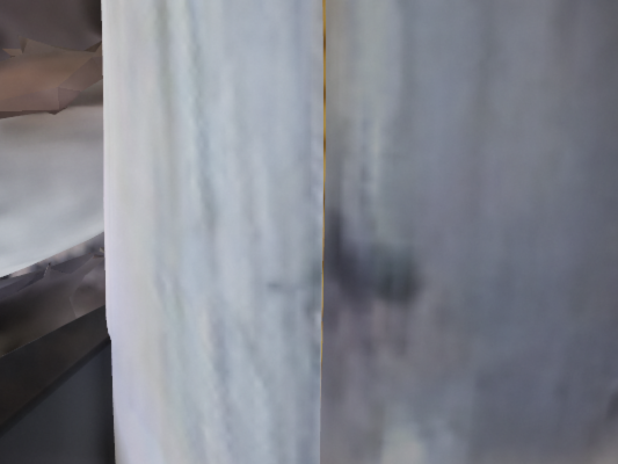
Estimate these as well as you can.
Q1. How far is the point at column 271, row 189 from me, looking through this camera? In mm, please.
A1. around 63 mm

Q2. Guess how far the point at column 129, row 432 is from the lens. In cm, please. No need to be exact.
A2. around 8 cm

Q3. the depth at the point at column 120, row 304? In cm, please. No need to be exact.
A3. around 8 cm

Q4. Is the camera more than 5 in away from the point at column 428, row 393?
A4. no

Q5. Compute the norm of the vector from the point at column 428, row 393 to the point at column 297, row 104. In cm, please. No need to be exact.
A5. around 3 cm

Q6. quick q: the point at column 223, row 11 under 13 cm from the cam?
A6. yes

